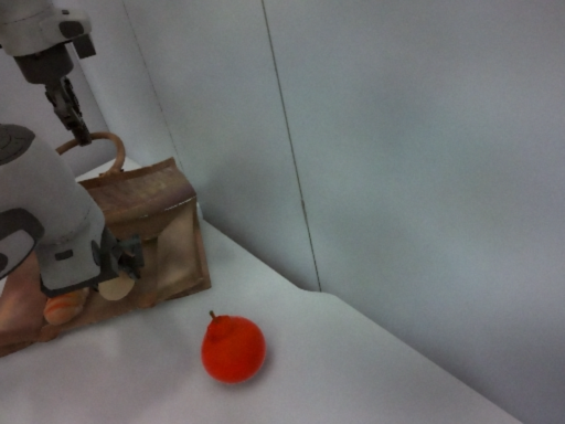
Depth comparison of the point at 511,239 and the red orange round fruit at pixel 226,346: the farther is the red orange round fruit at pixel 226,346.
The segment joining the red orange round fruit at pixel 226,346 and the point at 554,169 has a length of 0.410 m.
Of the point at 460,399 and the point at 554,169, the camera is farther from the point at 460,399.
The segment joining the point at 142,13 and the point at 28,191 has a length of 0.383 m.
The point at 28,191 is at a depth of 0.491 m.
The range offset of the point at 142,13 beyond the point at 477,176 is 0.357 m.
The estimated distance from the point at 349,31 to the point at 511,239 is 0.224 m.
